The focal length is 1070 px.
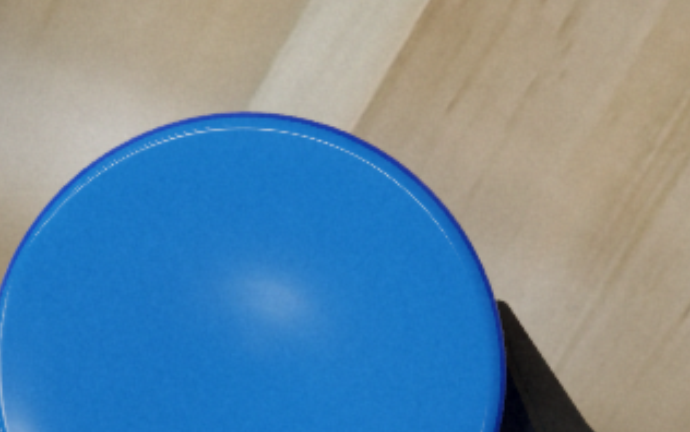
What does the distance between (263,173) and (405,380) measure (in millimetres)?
30

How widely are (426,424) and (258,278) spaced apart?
0.03m

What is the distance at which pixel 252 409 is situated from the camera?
127 millimetres

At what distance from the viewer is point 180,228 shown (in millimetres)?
127

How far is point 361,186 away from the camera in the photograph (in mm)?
128

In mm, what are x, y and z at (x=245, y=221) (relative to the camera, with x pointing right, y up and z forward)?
(-12, -1, 128)

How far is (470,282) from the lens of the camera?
12.8cm

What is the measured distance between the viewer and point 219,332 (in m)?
0.13

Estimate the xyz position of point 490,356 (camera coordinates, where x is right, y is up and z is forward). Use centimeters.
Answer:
(1.7, -1.7, 12.7)

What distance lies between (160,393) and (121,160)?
0.093 feet

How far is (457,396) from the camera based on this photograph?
0.13m

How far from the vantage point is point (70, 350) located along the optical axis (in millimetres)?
125

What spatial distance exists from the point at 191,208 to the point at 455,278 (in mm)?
33

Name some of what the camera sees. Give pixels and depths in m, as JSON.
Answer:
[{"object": "blue cup", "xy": [254, 291], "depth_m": 0.128}]

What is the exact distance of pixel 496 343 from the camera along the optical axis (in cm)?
12.8
